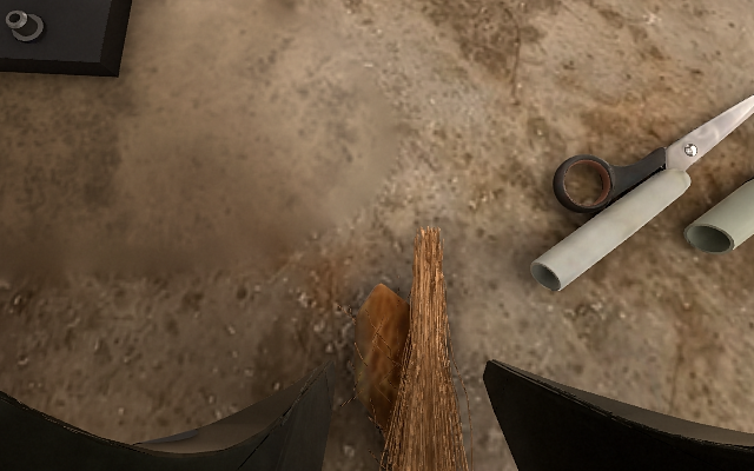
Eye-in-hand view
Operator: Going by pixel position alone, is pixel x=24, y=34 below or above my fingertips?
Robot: In the photo, pixel x=24, y=34 is above the fingertips.
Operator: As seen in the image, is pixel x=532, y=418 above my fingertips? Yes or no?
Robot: No.
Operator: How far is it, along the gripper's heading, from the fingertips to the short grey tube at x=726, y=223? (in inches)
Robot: 1.5in forward.
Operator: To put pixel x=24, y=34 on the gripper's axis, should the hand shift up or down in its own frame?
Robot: Move up.
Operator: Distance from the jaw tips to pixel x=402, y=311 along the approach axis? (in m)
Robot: Estimated 0.016m.
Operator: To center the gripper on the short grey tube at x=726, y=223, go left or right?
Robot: I'm going with right.
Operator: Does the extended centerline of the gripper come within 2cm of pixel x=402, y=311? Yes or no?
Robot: Yes.
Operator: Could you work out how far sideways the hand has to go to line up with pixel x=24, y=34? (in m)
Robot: Probably 0.187m left.
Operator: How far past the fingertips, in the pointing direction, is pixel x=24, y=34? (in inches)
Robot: About 3.6in, forward only.
